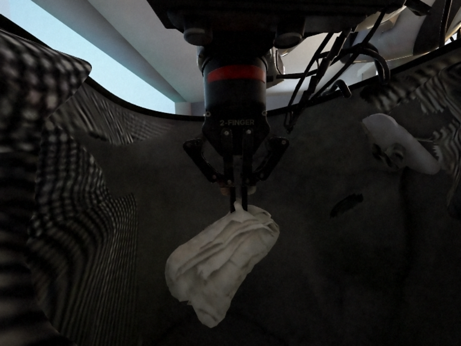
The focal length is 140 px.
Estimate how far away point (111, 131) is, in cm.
14.8
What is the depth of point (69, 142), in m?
0.096
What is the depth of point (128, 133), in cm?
18.5
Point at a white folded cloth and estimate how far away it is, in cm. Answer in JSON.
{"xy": [219, 257], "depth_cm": 13.4}
